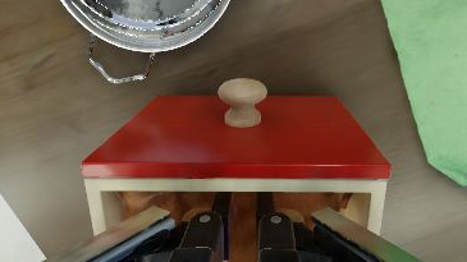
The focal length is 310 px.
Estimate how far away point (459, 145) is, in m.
0.22
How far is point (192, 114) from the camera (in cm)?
16.3
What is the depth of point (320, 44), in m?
0.20
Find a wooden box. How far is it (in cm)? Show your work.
Location: (155, 156)
Edge pixels: (88, 156), (386, 157)
Size in pixels = sqrt((386 - 88)^2 + (157 - 156)^2) = 298 px
Actual size ≈ 11.3 cm
Depth = focal length * actual size / size in pixels = 310 * 11.3 / 298 = 11.8 cm
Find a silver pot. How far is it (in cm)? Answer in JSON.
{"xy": [97, 27], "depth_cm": 16.8}
